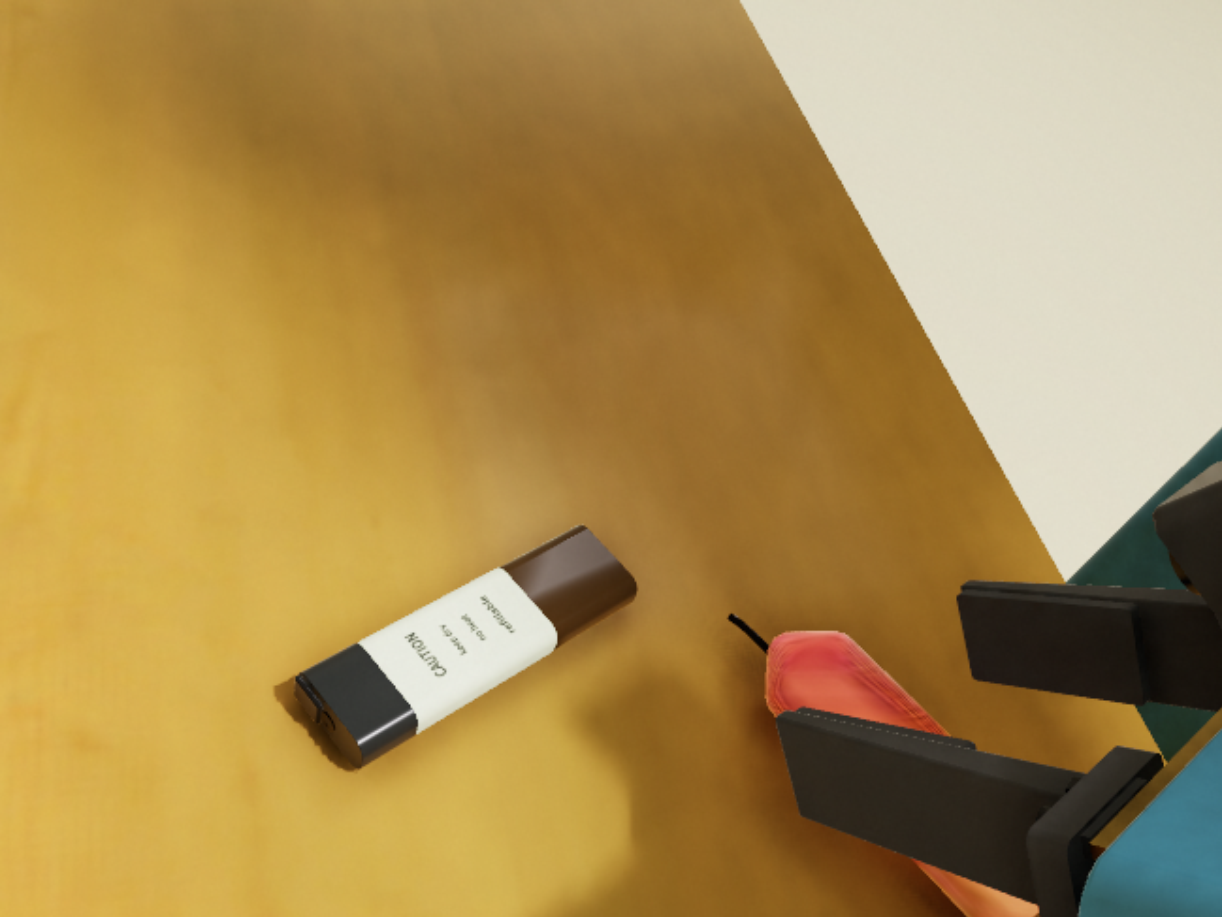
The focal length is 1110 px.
For the lighter, the width is 2.4 cm.
From where the picture was taken, the lighter is about 27.1 cm away.
